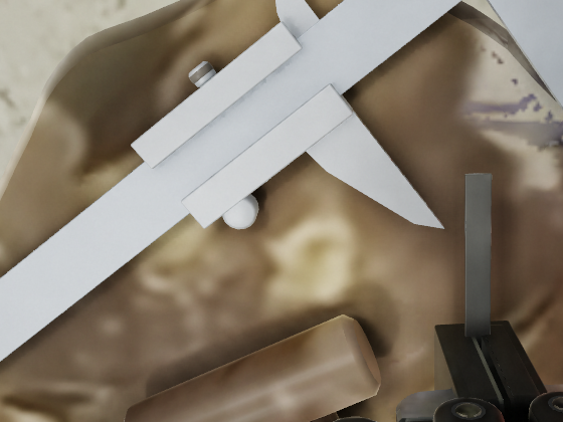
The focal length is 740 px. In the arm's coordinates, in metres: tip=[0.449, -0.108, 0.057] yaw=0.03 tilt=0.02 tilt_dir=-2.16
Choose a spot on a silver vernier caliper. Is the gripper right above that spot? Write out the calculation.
Silver vernier caliper: pixel (306, 72)
Where the gripper would land: (459, 329)
Gap right in the image ~ -0.036 m
Gap up in the image ~ 0.067 m
Image right, in the arm's axes = (cos(yaw), sin(yaw)) = (cos(0.03), sin(0.03)) = (1.000, 0.030)
Image up, in the arm's axes = (-sin(yaw), cos(yaw)) = (-0.030, 1.000)
Move = gap right * image right + gap up * image up = -0.036 * (1.000, 0.030) + 0.067 * (-0.030, 1.000) = (-0.038, 0.066) m
New position = tip + move = (0.449, -0.108) + (-0.038, 0.066) = (0.411, -0.042) m
Distance to move = sqrt((-0.038)**2 + 0.066**2) = 0.076 m
Lined up (within 0.02 m)? 0.076 >= 0.02, so no
